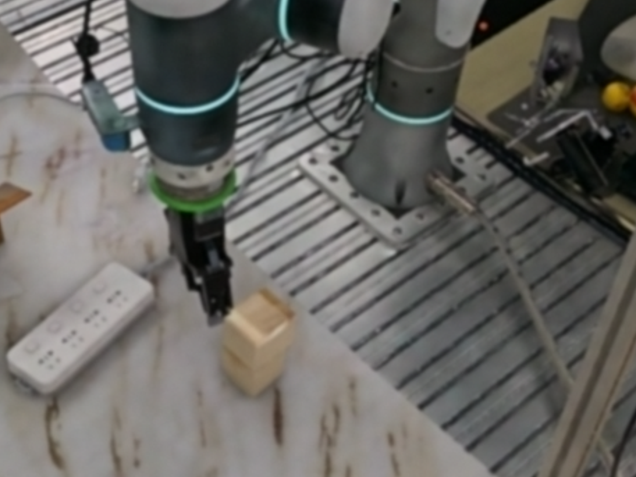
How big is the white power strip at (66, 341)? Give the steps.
Real size ≈ 24.4 cm
Endpoints: (16, 386), (151, 265)
Apparent size = √((151 − 16)² + (386 − 265)²) = 181 px
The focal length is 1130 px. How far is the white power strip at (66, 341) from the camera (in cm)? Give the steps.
Depth = focal length × real size ÷ apparent size = 1130 × 24.4 ÷ 181 = 152.3 cm
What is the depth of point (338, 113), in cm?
180.5
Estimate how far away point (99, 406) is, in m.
1.407
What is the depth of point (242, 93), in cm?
183.6
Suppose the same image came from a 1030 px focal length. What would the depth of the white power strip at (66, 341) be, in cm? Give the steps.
Depth = focal length × real size ÷ apparent size = 1030 × 24.4 ÷ 181 = 138.9 cm
